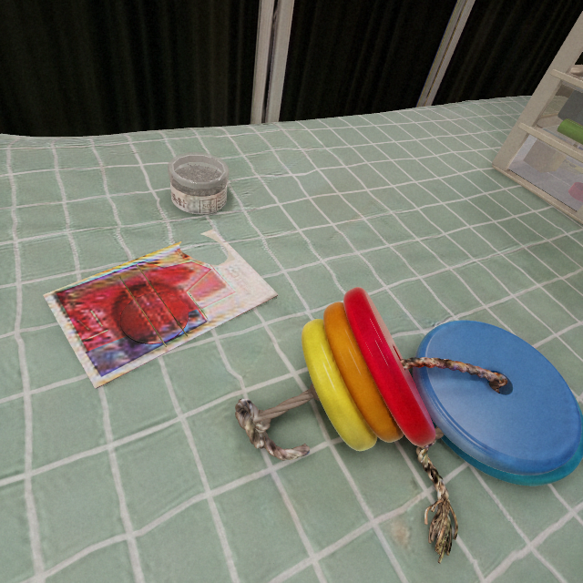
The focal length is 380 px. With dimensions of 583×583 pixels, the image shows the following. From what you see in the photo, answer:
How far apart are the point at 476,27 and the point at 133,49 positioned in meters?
0.810

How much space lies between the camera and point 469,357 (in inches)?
10.04

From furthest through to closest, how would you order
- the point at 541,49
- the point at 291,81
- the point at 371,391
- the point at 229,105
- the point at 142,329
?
the point at 541,49, the point at 291,81, the point at 229,105, the point at 142,329, the point at 371,391

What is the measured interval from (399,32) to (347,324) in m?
0.906

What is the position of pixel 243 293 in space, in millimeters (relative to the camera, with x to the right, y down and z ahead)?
(-38, 2, 297)

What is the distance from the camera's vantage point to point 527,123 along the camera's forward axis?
478 millimetres

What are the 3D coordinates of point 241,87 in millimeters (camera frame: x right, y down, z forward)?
(-100, -409, 759)

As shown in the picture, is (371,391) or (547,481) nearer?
(371,391)

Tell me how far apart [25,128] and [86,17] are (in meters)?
0.155

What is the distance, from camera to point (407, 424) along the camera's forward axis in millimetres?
183

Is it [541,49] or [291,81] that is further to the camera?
[541,49]

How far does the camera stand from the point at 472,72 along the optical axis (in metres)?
0.978

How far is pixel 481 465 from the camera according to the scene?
0.738 feet

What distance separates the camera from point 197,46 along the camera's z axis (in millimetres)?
620

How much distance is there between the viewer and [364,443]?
0.630 ft

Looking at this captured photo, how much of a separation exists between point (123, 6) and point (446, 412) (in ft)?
1.986

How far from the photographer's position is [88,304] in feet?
0.875

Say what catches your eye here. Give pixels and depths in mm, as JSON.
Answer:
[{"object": "clear round container", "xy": [205, 199], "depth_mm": 344}, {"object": "red disc", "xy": [384, 352], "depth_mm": 182}, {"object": "yellow disc", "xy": [315, 335], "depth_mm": 200}, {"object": "rope", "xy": [496, 379], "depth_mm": 237}, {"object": "orange disc", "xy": [348, 356], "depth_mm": 189}]
